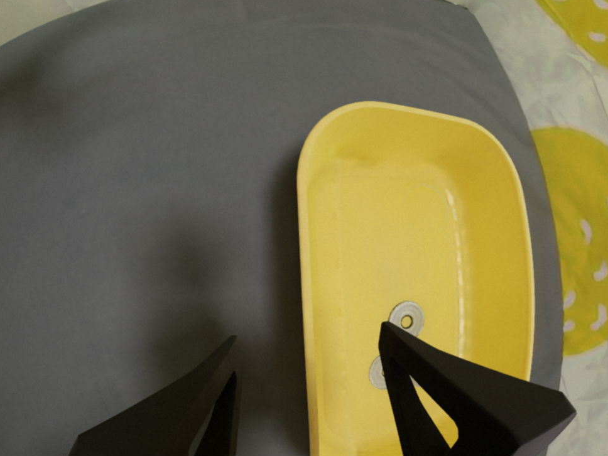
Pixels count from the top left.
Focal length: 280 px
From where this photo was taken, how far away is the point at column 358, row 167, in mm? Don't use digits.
two hundred seven millimetres
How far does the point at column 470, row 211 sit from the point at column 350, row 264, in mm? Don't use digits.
one hundred fourteen millimetres
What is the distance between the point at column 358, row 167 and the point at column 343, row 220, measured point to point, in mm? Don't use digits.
forty-three millimetres
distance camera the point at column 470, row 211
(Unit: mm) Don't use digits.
two hundred eight millimetres
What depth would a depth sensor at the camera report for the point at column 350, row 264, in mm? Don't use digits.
one hundred ninety-five millimetres
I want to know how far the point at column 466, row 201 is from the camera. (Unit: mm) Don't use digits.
two hundred ten millimetres
